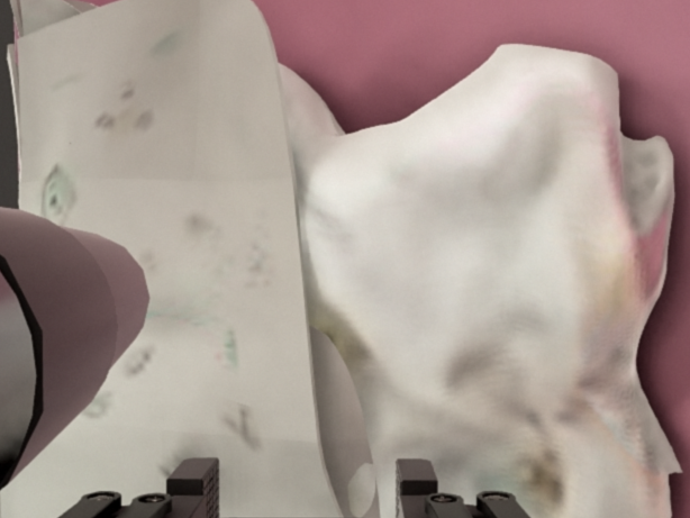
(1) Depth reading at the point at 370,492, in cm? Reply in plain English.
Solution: Relative to the camera, the point at 370,492 sits at a depth of 20.5 centimetres.
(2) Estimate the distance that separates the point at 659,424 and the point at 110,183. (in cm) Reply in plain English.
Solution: A straight line from the point at 659,424 to the point at 110,183 would be 15.3 centimetres long.
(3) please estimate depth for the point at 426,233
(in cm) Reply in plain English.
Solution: The distance from the camera to the point at 426,233 comes out to 20.2 centimetres.
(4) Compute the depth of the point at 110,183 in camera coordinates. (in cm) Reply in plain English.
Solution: In camera coordinates, the point at 110,183 has a depth of 22.4 centimetres.
